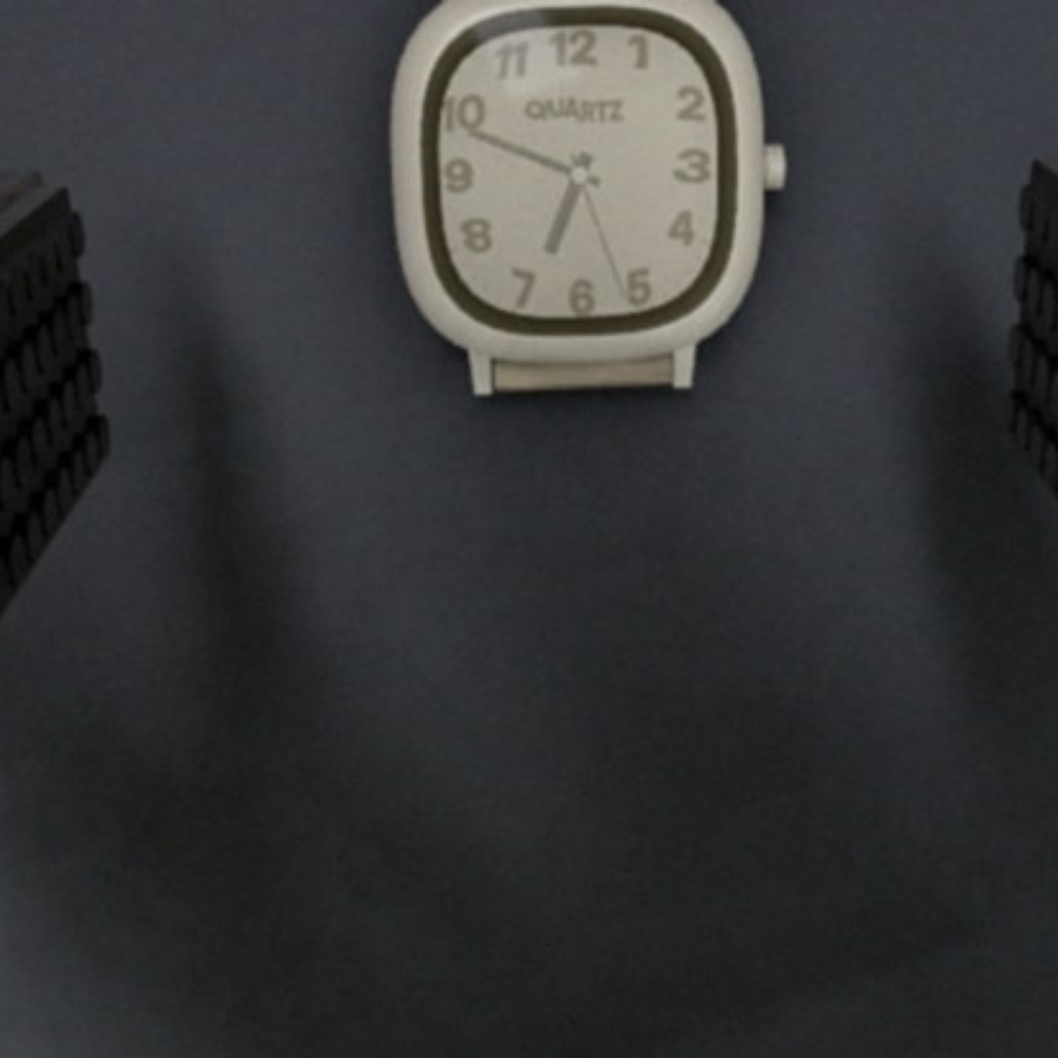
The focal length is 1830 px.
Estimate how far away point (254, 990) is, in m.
0.187
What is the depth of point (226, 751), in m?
0.186
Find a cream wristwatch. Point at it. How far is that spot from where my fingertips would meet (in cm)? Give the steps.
Where the fingertips would meet: pixel (552, 297), depth ≈ 13.4 cm
Cream wristwatch: pixel (575, 113), depth ≈ 16.4 cm
Forward = object depth - fingertip depth = 16.4 - 13.4 = 3.0 cm
Right of the fingertips ≈ 0.2 cm
Down from the fingertips ≈ -2.2 cm
Total distance = √(forward² + right² + down²) = √(3.0² + 0.2² + (-2.2)²) = 3.7 cm
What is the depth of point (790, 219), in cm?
18.2
